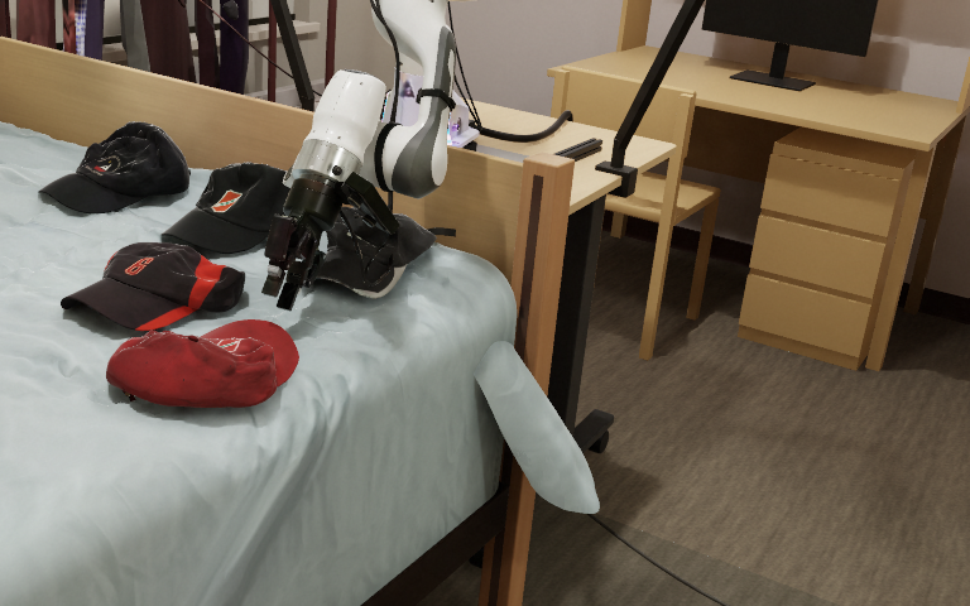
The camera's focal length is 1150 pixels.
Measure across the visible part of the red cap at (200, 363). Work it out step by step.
Real size: about 24.8 cm
Edges: (107, 363), (297, 363)
Apparent size = 297 - 107 = 190 px
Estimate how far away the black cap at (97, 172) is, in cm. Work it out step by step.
Real size: about 24.5 cm
Edges: (40, 189), (180, 150)
Apparent size = sqrt((180 - 40)^2 + (189 - 150)^2) = 145 px
Distance = focal length * real size / apparent size = 1150 * 24.5 / 145 = 194.3 cm
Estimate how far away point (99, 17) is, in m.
3.017
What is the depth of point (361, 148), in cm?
161.4
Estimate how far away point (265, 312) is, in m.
1.666
